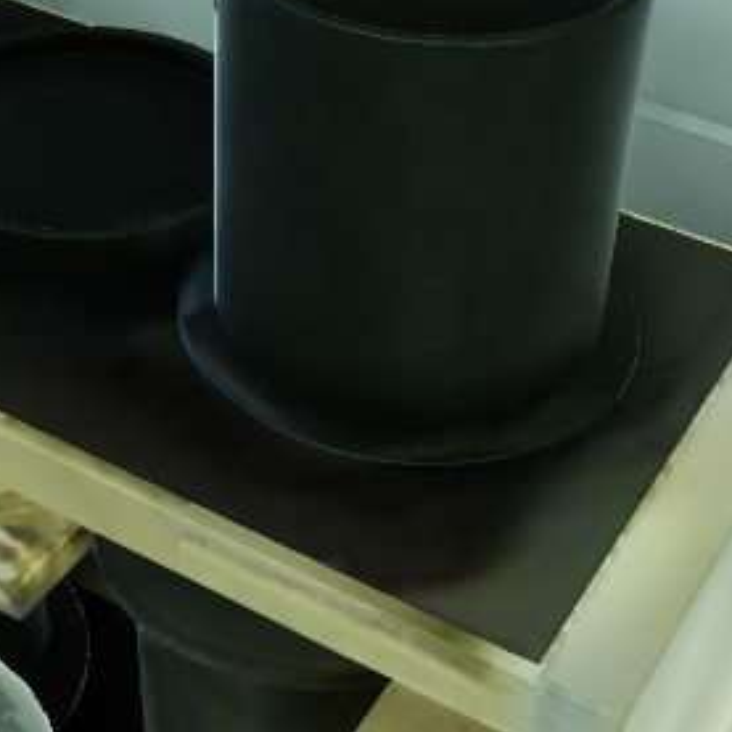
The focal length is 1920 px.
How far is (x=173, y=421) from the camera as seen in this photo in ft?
1.056

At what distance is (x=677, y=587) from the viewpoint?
0.985ft

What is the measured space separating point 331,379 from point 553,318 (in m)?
0.037

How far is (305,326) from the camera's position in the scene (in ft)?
1.021

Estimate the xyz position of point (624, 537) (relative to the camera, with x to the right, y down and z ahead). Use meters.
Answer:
(0.041, 0.027, 0.310)

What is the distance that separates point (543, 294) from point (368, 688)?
0.281 feet

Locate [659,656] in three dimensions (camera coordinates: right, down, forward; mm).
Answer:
(43, 43, 290)

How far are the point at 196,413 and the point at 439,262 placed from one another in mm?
54

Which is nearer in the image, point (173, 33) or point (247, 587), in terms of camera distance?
point (247, 587)

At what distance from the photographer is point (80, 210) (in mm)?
356

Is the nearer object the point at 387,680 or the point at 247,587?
the point at 247,587

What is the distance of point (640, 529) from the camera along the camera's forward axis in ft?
1.014

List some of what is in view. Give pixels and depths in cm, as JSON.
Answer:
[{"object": "black container", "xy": [424, 194], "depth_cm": 28.7}, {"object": "shallow black disc", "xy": [133, 109], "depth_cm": 38.2}]

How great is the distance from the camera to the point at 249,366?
327 millimetres

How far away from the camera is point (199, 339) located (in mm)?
334

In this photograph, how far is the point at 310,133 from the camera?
286mm

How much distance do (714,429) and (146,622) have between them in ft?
0.343
